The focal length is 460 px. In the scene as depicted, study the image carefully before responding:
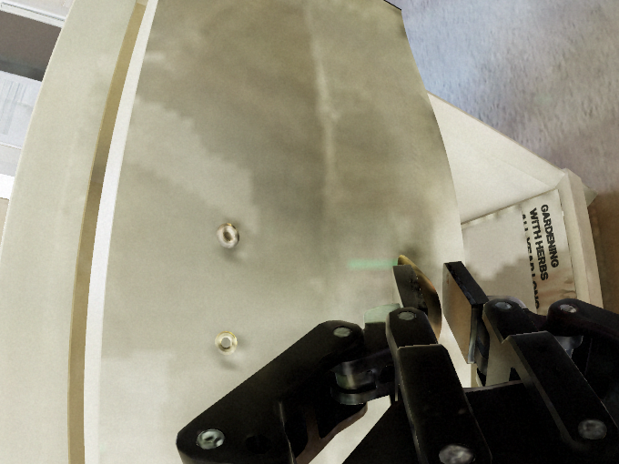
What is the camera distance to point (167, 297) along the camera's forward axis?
0.413ft

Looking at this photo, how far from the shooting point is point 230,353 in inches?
5.21

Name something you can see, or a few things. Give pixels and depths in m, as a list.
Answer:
- magazine (541, 241): 0.545 m

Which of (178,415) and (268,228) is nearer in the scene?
(178,415)

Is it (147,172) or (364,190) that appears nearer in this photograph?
(147,172)

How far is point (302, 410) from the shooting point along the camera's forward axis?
0.10 meters

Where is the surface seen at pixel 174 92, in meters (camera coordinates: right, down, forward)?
(-0.046, -0.046, 0.146)

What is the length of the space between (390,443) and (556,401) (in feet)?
0.11

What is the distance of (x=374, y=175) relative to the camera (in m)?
0.19

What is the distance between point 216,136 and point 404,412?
106 millimetres

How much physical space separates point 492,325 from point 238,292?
7.5 centimetres

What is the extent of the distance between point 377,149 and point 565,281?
1.423ft

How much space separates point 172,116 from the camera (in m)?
0.14

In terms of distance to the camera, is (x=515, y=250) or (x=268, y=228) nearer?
(x=268, y=228)

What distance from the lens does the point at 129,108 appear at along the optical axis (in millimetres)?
137

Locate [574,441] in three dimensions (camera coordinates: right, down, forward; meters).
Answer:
(0.045, 0.036, 0.064)

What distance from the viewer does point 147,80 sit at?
14.1 centimetres

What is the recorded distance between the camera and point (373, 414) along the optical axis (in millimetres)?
156
